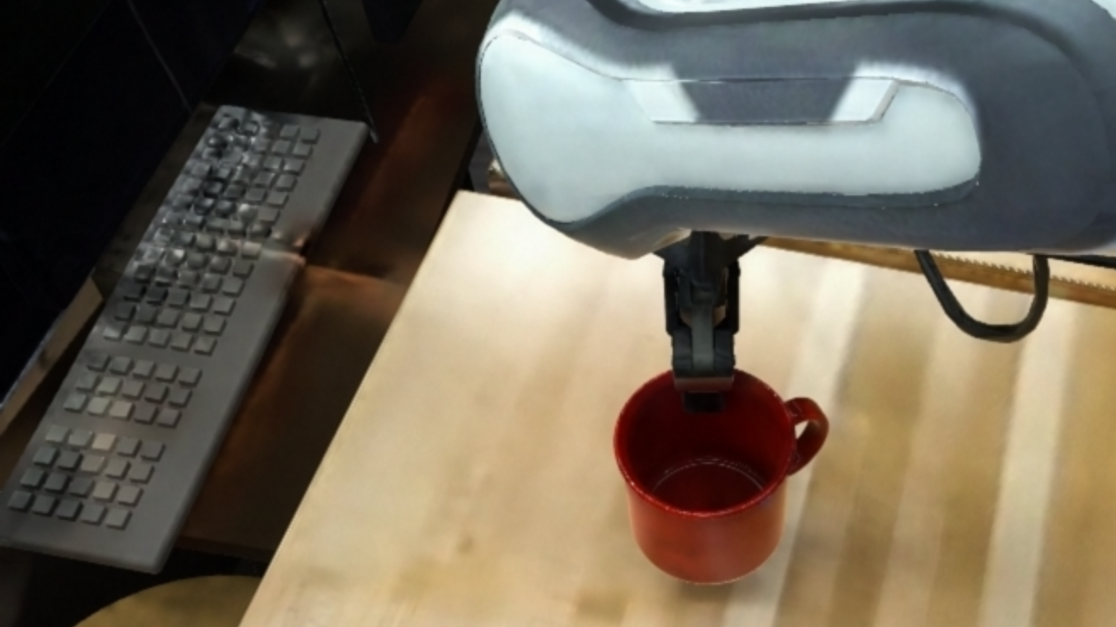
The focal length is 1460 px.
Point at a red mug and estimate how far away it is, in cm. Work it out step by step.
Position in the image: (702, 536)
Edge pixels: (658, 568), (747, 372)
Apparent size = √((747 - 658)² + (568 - 372)²) = 215 px
True size ≈ 11.0 cm
Distance = focal length · true size / apparent size = 1460 · 11.0 / 215 = 74.7 cm
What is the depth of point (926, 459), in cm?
83.2
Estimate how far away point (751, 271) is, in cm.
92.7
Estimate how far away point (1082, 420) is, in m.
0.84
